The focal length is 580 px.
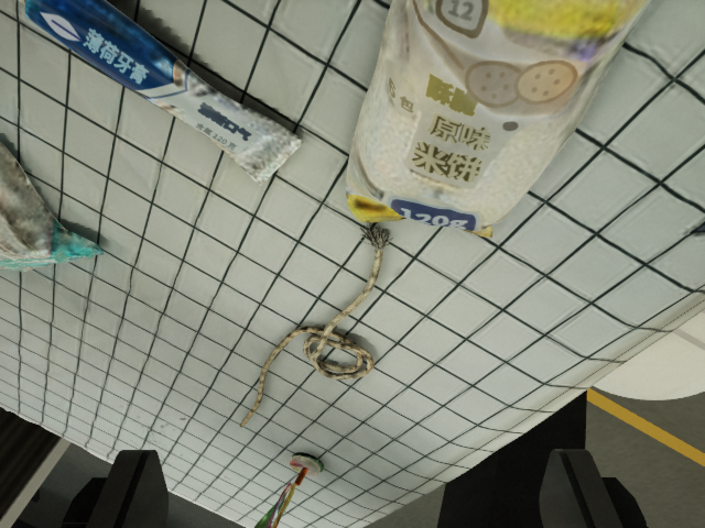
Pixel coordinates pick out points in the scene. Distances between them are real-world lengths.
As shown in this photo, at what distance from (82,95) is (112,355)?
36.0 cm

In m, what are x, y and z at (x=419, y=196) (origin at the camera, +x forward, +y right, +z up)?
(0.318, 0.037, 0.037)

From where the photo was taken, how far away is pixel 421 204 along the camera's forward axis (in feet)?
1.058

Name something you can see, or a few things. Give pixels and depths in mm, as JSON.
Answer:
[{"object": "rope", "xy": [322, 341], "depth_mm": 491}]

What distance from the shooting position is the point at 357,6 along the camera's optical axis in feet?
0.996

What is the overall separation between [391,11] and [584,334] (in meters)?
0.268

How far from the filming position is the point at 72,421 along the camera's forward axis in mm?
865

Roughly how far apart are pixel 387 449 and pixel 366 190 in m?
0.370

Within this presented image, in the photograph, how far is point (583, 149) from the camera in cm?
32.0

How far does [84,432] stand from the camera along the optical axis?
2.895ft

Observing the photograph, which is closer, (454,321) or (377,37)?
(377,37)

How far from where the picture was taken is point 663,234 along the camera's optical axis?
0.342 meters

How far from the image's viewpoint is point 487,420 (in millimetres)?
531

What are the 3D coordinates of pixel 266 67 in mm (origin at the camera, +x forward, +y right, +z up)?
(346, -52, 118)

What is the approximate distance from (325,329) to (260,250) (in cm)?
8.6

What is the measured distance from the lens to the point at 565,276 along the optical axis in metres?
0.386

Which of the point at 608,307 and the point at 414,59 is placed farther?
the point at 608,307

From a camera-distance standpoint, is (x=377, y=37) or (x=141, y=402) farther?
(x=141, y=402)
